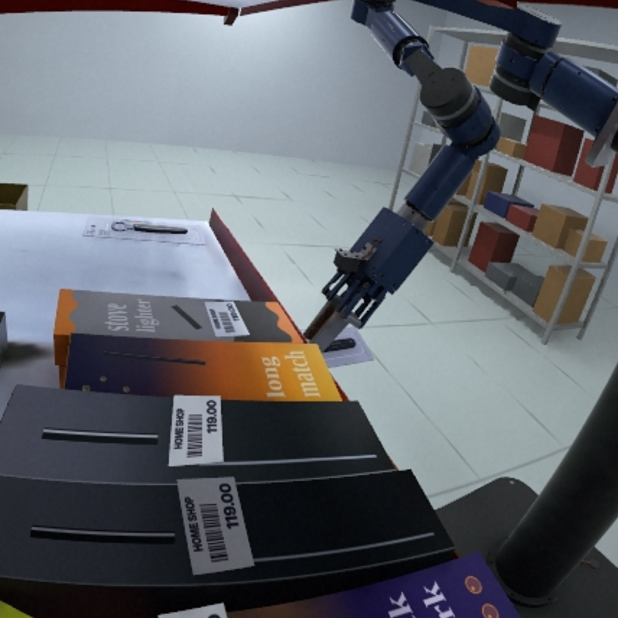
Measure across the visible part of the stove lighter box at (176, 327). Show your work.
True size: about 17.7 cm
Edges: (54, 327), (293, 327)
Size in the image = 293 - 54 = 239 px
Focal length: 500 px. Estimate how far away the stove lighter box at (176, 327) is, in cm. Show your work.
Depth = focal length * true size / size in the image = 500 * 17.7 / 239 = 37.0 cm
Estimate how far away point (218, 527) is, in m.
0.184
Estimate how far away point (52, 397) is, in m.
0.237
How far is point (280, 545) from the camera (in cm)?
18.1
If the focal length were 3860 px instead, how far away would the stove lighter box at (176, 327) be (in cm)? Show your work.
Depth = focal length * true size / size in the image = 3860 * 17.7 / 239 = 285.9 cm
